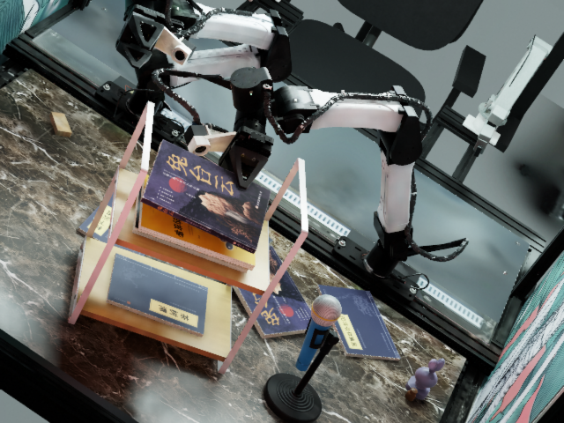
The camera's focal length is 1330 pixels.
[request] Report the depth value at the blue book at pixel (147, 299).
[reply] 2.36m
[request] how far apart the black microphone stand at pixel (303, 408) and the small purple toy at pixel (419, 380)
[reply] 0.29m
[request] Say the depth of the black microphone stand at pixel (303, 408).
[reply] 2.38m
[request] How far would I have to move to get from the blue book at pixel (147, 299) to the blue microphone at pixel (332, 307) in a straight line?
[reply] 0.35m
